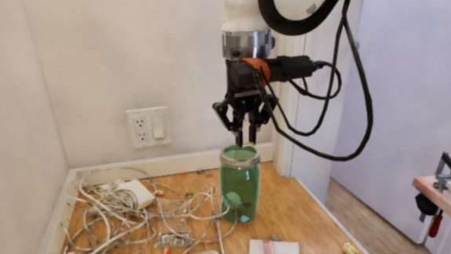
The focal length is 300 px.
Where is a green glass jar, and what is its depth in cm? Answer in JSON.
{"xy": [240, 178], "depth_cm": 62.6}
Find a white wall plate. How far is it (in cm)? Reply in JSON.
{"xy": [136, 129], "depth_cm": 81.7}
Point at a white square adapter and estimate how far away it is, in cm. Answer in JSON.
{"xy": [137, 188], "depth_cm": 74.4}
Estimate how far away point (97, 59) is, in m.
0.723
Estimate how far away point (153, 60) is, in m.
0.757
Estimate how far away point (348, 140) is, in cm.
202.4
